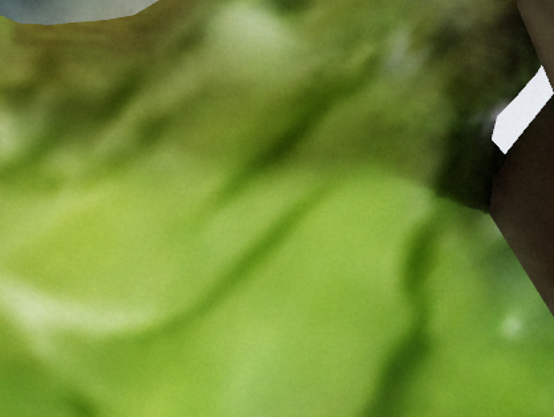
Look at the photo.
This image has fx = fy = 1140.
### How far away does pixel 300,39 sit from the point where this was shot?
9.4cm

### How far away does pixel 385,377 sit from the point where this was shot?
10.4cm

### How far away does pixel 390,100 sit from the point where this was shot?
9.8cm

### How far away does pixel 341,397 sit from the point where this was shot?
10.3cm

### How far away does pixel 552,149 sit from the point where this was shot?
9.8cm

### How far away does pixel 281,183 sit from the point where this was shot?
9.5cm

